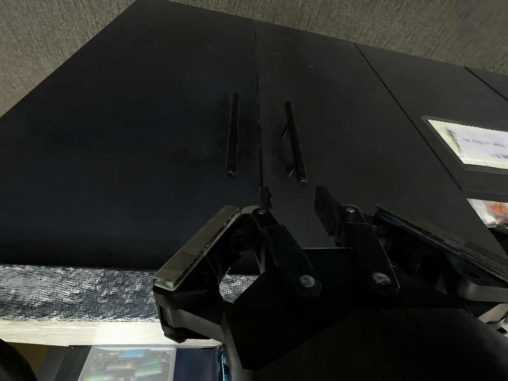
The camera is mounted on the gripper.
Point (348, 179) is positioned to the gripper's right.
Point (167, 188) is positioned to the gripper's left.
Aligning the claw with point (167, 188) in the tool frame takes 124 mm left and 20 mm down.
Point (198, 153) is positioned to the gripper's left.
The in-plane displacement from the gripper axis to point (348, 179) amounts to 101 mm right and 34 mm down.
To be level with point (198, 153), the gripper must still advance 118 mm.
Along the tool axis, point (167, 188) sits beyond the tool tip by 63 mm.
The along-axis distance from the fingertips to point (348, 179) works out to 122 mm.
